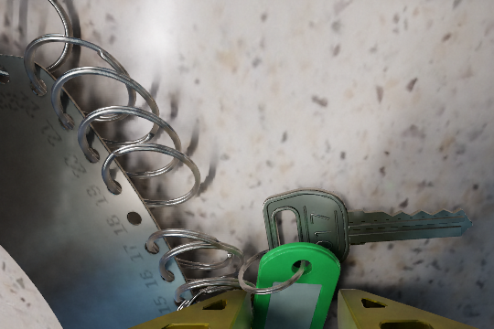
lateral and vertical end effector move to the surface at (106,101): left 4.9 cm, then up 6.0 cm
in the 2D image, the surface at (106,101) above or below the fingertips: above
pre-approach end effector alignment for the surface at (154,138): left 3.7 cm, then up 5.0 cm
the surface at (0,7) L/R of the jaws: left
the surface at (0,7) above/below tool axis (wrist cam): up 8.2 cm
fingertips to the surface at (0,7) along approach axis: 1.0 cm
